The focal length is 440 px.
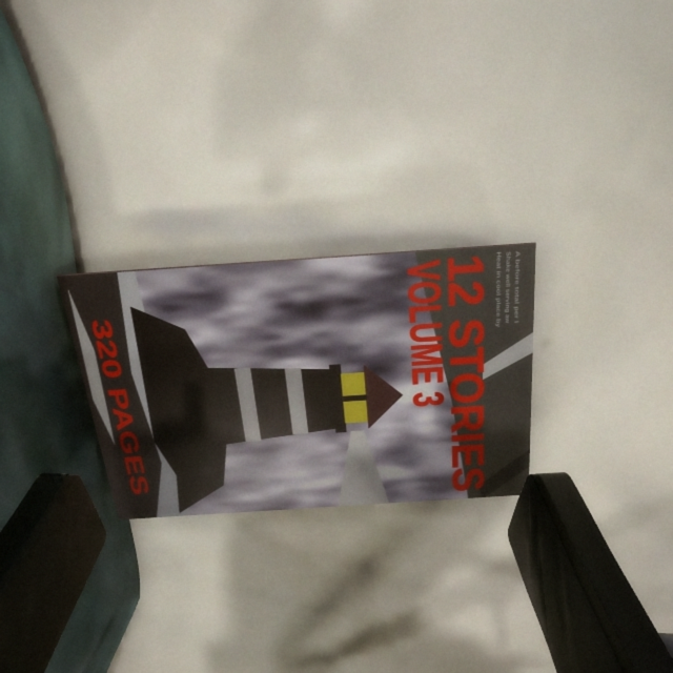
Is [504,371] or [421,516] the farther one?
[421,516]

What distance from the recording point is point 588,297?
0.625 ft

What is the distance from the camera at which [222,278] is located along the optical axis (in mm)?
156

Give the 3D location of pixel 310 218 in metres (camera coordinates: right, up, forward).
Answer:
(-0.011, 0.049, 0.181)

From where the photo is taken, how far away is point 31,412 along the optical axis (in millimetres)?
146

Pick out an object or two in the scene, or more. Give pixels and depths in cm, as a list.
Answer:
- book (415, 369): 16.6 cm

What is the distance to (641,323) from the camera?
0.19m

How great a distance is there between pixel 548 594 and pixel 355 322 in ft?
0.34

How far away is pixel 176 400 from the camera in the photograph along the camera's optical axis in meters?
0.17

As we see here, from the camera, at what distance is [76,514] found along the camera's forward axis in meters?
0.08

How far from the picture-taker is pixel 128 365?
16.5 centimetres

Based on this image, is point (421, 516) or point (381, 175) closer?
point (381, 175)

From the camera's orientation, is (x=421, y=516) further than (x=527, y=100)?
Yes

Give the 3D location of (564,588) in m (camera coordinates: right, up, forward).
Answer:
(0.037, -0.041, 0.070)

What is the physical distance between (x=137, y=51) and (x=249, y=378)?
132 mm

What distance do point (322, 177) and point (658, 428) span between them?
0.20 meters

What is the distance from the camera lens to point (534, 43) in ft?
0.56

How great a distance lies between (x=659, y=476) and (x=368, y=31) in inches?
9.55
